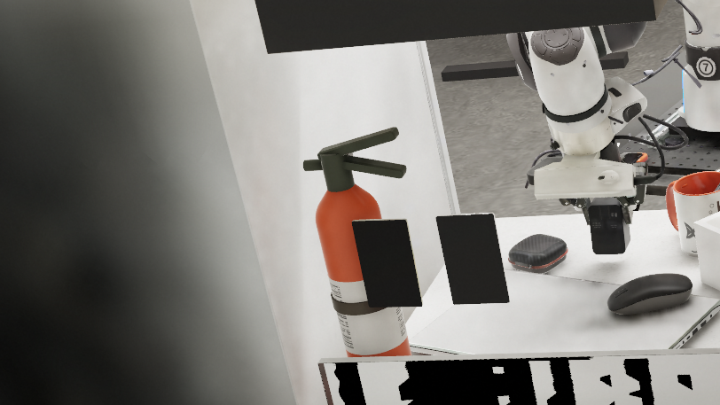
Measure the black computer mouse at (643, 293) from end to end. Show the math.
Physical size ≈ 11.4 cm
Edge pixels: (607, 301), (692, 284)
Size in pixels = √((692 − 607)² + (301 − 284)²) = 87 px
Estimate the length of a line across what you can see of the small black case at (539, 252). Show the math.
Physical size ≈ 8.2 cm
Edge pixels: (509, 249), (566, 256)
Size in pixels = √((566 − 509)² + (256 − 249)²) = 57 px
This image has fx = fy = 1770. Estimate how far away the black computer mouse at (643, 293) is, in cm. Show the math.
Depth = focal length × physical size / size in pixels = 1770 × 11.4 / 87 = 231.9 cm
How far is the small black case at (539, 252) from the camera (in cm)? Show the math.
Depth = focal length × physical size / size in pixels = 1770 × 8.2 / 57 = 254.6 cm
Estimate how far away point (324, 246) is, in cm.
215.5
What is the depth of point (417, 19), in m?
1.93
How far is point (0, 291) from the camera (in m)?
2.33
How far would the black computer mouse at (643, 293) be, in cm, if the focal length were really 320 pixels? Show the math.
Depth = focal length × physical size / size in pixels = 320 × 11.4 / 87 = 41.9 cm
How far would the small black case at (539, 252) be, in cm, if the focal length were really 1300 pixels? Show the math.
Depth = focal length × physical size / size in pixels = 1300 × 8.2 / 57 = 187.0 cm
